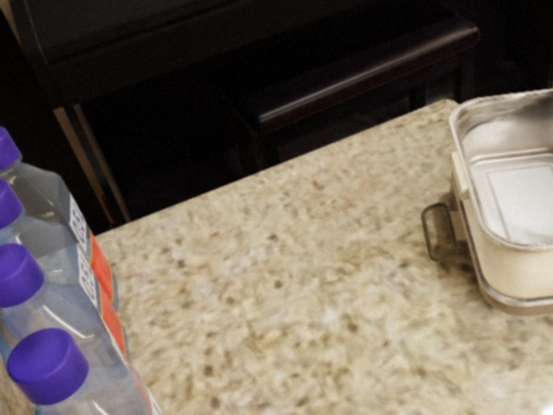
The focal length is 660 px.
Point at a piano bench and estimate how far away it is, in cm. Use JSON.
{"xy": [305, 100], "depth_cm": 143.3}
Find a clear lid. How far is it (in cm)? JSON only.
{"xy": [530, 307], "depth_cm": 47.7}
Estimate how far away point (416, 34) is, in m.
1.550
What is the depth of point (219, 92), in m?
1.816
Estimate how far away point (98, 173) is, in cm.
156.1
